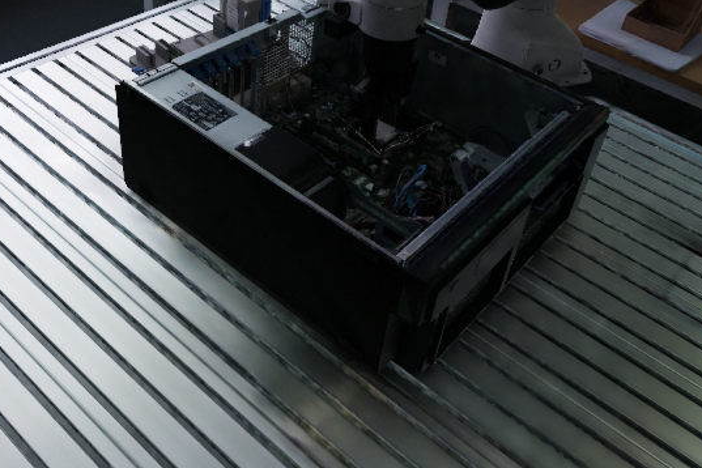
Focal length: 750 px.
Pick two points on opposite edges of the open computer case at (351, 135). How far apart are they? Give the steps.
True size ~ 49.6 cm
Endpoints: (223, 38), (523, 266)
Size in the image = sqrt((523 - 223)**2 + (266 - 38)**2) = 377 px
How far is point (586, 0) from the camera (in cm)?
180.5
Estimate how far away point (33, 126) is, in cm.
110.4
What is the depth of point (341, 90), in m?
1.198
